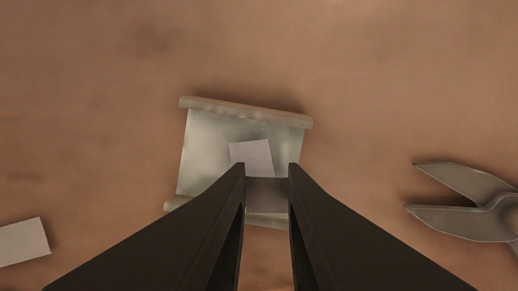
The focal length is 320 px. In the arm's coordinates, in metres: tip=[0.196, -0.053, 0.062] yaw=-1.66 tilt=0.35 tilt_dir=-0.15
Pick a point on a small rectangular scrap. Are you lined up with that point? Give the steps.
Small rectangular scrap: at (19, 235)
Going straight down, the gripper lands at: (266, 156)
Offset right in the picture: about -0.120 m
Offset up in the picture: about -0.039 m
Picture right, in the arm's axes = (cos(yaw), sin(yaw)) = (cos(-1.66), sin(-1.66)) = (-0.089, -0.996)
Picture up, in the arm's axes = (-sin(yaw), cos(yaw)) = (0.996, -0.089)
Move = offset right * picture right + offset up * picture up = -0.120 * (-0.089, -0.996) + (-0.039) * (0.996, -0.089) = (-0.028, 0.123) m
Target = tip + move = (0.196, -0.053) + (-0.028, 0.123) = (0.168, 0.070) m
Distance to move = sqrt((-0.028)^2 + 0.123^2) = 0.126 m
Lined up (within 0.02 m)? 0.126 >= 0.02, so no
